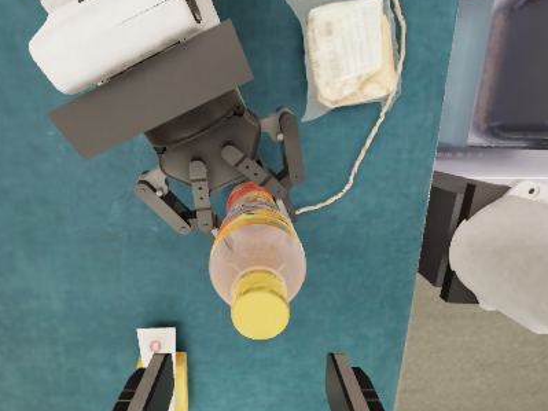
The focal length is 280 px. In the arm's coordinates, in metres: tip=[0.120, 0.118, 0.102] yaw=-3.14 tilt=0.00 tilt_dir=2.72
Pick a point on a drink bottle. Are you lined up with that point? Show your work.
Drink bottle: pixel (235, 242)
Where the gripper would land: (250, 334)
Error right in the image ≈ -0.010 m
Error up in the image ≈ 0.033 m
Image right, in the arm's axes = (cos(yaw), sin(yaw)) = (cos(-3.14), sin(-3.14)) = (-1.000, -0.002)
Image up, in the arm's axes = (-sin(yaw), cos(yaw)) = (0.002, -1.000)
Move = error right · image right + error up · image up = -0.010 · (-1.000, -0.002) + 0.033 · (0.002, -1.000) = (0.010, -0.033) m
Goal = tip + move = (0.120, 0.118) + (0.010, -0.033) = (0.130, 0.085) m
Length of the move = √(0.010² + (-0.033)²) = 0.034 m
Lined up (within 0.02 m)? 0.034 ≥ 0.02, so no
